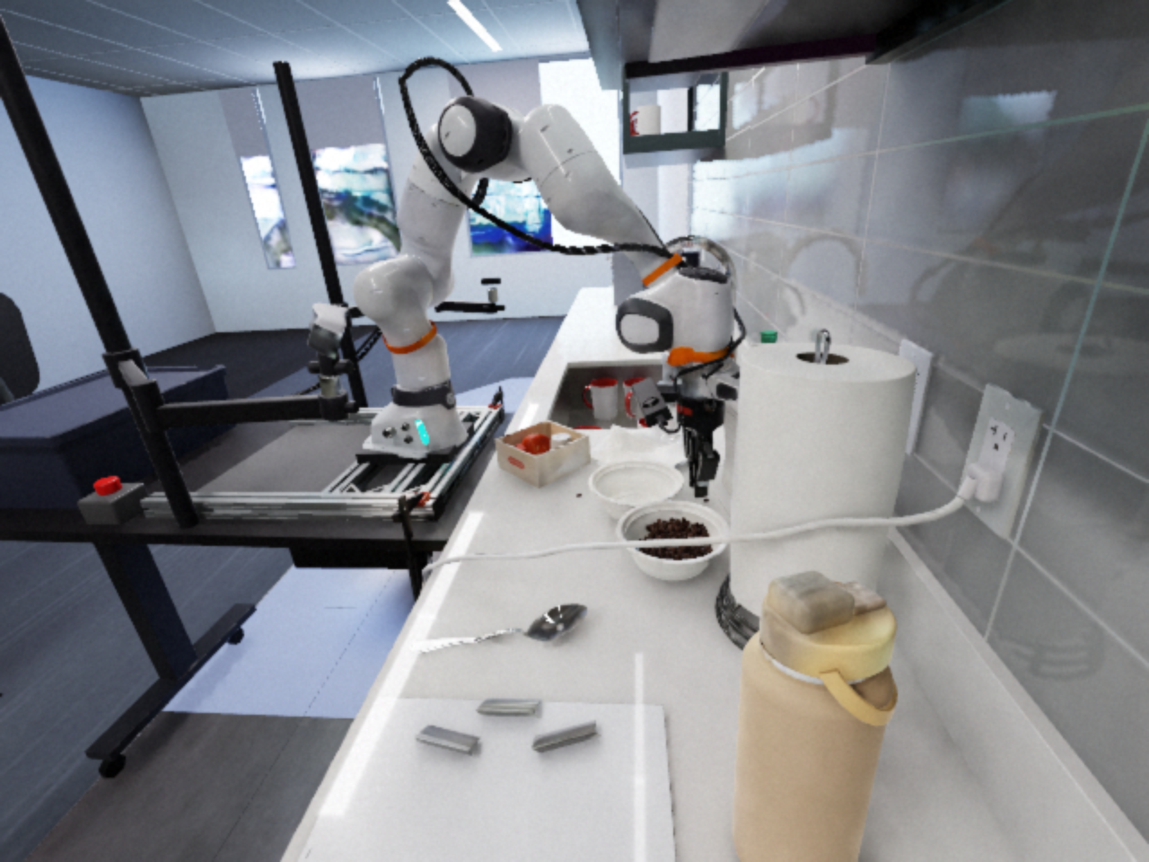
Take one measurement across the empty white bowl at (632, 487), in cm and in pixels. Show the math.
Real span ≈ 8.5 cm
Edges: (628, 459), (644, 504)
Span in the image = √((644 − 628)² + (504 − 459)²) = 48 px
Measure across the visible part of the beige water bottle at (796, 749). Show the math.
Real span ≈ 9.2 cm
Edges: (736, 746), (879, 755)
Span in the image = √((879 − 736)² + (755 − 746)²) = 143 px
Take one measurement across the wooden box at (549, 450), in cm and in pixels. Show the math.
Real span ≈ 17.9 cm
Edges: (502, 469), (588, 435)
Span in the image = √((588 − 502)² + (469 − 435)²) = 92 px
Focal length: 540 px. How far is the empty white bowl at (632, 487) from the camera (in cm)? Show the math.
Depth = focal length × real span / span in the image = 540 × 8.5 / 48 = 95.6 cm
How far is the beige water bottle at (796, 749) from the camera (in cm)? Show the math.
Depth = focal length × real span / span in the image = 540 × 9.2 / 143 = 34.7 cm
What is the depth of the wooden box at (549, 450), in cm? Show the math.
Depth = focal length × real span / span in the image = 540 × 17.9 / 92 = 105.1 cm
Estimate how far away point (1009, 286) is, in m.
0.44
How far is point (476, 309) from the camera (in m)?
1.53
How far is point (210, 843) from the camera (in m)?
1.28
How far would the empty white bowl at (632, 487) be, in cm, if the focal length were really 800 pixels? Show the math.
Depth = focal length × real span / span in the image = 800 × 8.5 / 48 = 141.7 cm
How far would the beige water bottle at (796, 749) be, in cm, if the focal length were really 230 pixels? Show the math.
Depth = focal length × real span / span in the image = 230 × 9.2 / 143 = 14.8 cm
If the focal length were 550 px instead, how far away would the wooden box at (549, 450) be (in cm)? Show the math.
Depth = focal length × real span / span in the image = 550 × 17.9 / 92 = 107.0 cm
